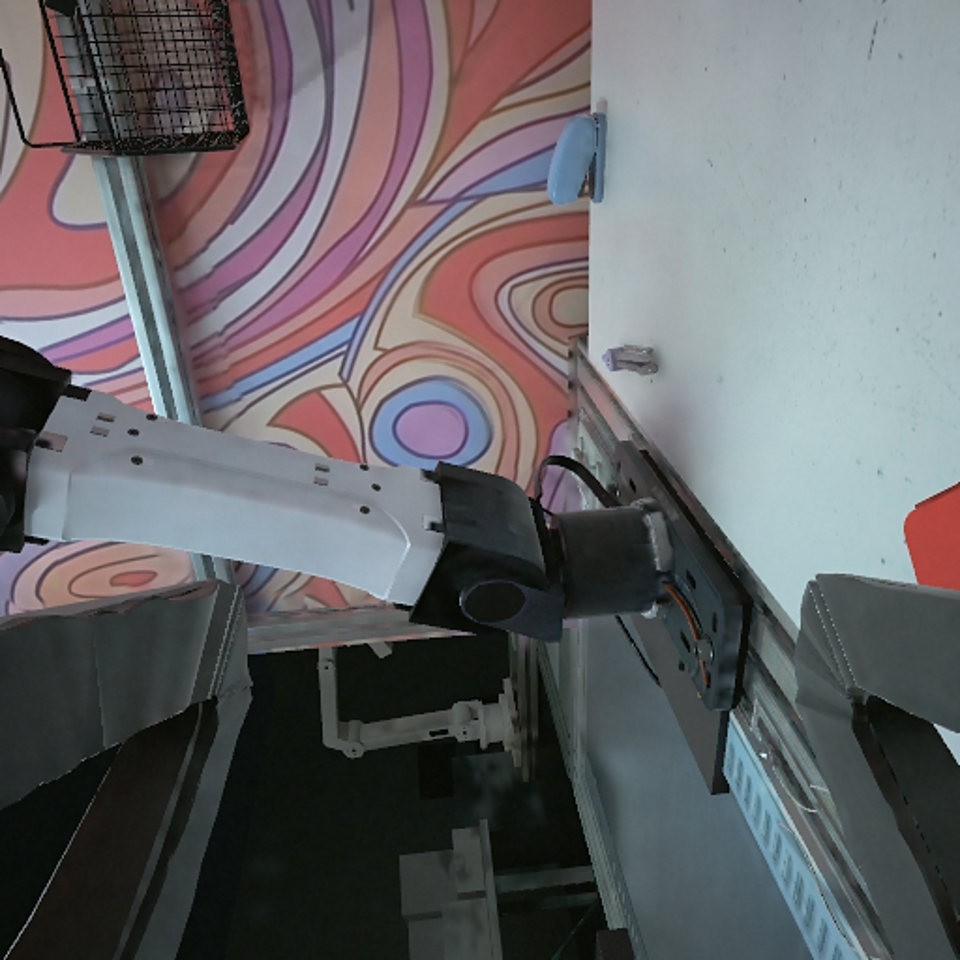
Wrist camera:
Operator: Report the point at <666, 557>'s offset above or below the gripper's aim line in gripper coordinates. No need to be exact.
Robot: Down: 14cm.
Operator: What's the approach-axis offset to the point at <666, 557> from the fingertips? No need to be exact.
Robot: 32cm.
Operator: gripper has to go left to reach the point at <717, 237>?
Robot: No.
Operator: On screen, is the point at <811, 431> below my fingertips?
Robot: No.
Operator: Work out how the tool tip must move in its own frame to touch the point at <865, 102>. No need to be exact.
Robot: Right: 12cm, up: 7cm, forward: 20cm.
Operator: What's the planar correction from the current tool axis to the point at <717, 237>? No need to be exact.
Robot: Right: 11cm, up: 3cm.
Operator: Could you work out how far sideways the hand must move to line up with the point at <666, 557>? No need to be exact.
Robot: Right: 10cm.
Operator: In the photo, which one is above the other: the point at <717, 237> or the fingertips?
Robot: The point at <717, 237>.
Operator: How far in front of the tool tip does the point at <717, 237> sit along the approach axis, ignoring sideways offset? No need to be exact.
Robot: 31cm.
